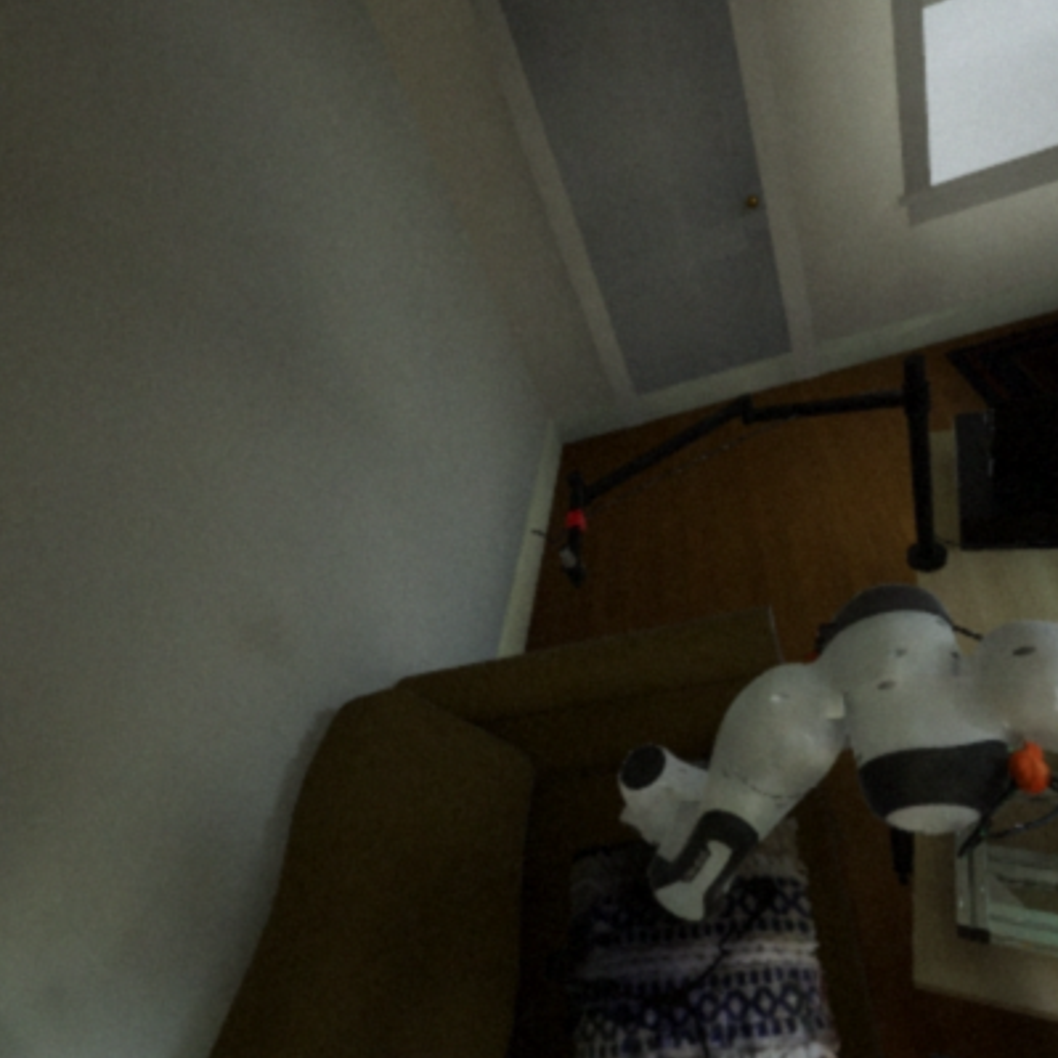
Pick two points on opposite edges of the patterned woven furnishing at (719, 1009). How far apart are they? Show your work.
Physical span ≈ 39.9 cm
Endpoints: (575, 1044), (827, 984)
Apparent span = √((827 - 575)² + (1044 - 984)²) = 259 px
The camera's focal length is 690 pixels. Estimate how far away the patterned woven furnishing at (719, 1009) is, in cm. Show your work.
Depth = focal length · physical span / apparent span = 690 · 39.9 / 259 = 106.3 cm
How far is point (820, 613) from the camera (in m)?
2.333
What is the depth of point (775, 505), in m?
2.846
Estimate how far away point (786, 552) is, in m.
2.612
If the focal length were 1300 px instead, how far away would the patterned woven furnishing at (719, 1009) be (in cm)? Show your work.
Depth = focal length · physical span / apparent span = 1300 · 39.9 / 259 = 200.3 cm
